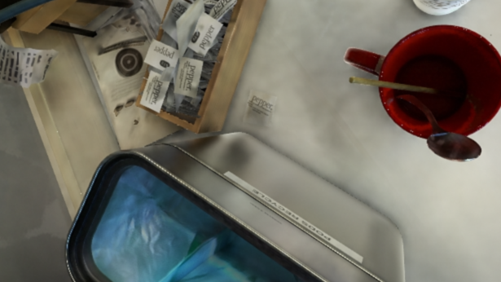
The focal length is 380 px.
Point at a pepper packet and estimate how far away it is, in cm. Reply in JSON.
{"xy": [150, 96], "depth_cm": 42.5}
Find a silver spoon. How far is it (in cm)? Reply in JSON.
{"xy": [463, 147], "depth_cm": 27.3}
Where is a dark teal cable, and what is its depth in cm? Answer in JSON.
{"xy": [0, 15], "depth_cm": 30.0}
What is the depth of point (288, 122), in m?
0.451
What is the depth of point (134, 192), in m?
0.330
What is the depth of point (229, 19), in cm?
42.6
